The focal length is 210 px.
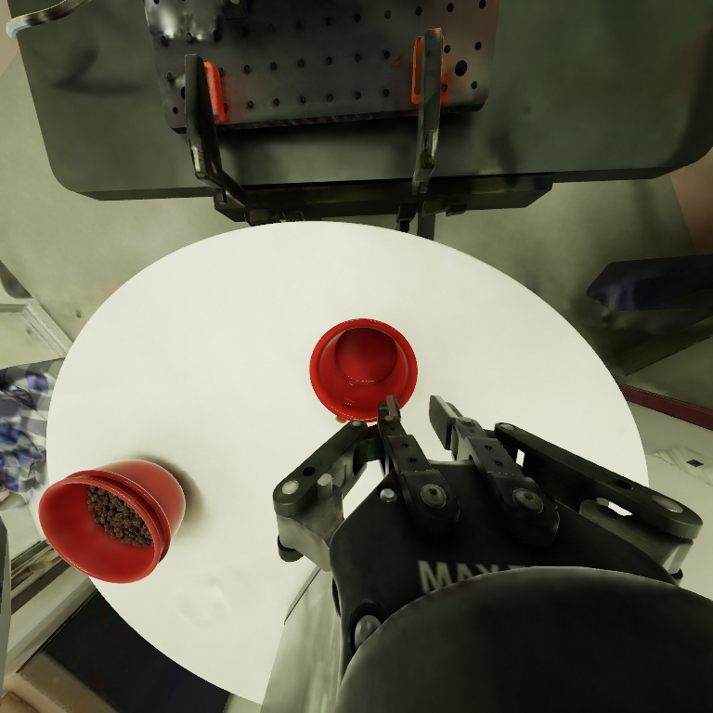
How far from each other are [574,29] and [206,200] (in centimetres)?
120.1

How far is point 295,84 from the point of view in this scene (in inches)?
7.79

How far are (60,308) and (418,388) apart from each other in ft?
6.065

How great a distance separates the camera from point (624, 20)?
0.190m

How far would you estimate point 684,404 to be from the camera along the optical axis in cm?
64.0

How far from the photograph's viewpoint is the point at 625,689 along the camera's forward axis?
2.0 cm

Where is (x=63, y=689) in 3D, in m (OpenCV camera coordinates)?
(-0.666, 0.757, 0.475)

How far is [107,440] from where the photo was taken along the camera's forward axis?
1.045 feet

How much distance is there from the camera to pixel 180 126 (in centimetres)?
21.3

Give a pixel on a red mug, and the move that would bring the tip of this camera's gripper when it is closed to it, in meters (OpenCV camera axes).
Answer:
[369,348], offset (-0.028, -0.049, 0.089)

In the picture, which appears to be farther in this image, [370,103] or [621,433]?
[621,433]

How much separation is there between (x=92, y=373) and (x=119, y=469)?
141 millimetres

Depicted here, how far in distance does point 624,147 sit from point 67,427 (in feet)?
2.607

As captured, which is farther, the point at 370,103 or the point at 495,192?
the point at 495,192

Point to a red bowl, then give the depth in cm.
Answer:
[82, 543], 29.2 cm

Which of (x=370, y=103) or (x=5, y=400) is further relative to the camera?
(x=5, y=400)

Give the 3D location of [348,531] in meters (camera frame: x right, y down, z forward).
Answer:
(-0.002, 0.050, 0.060)

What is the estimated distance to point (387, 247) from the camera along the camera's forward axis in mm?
231

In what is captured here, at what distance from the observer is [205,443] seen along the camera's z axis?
305mm
